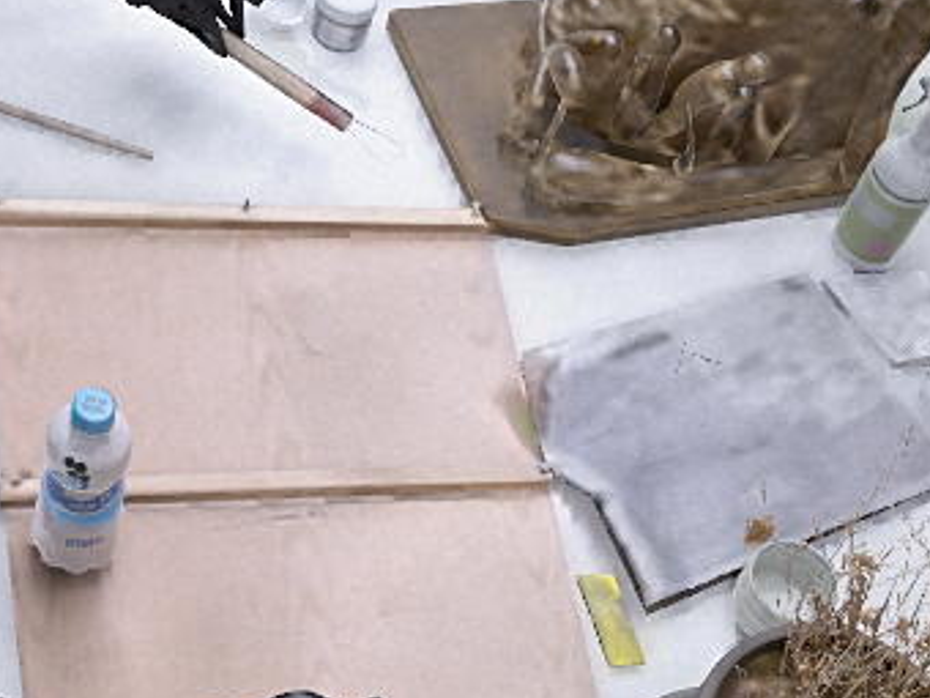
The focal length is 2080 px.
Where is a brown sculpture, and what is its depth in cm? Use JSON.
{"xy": [581, 124], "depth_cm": 200.1}
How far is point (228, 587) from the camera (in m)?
1.682
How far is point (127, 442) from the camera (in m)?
1.525
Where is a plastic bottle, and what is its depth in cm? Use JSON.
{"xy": [58, 532], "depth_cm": 158.7}
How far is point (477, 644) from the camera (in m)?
1.724
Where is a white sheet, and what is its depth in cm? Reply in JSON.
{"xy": [904, 307], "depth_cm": 202.1}
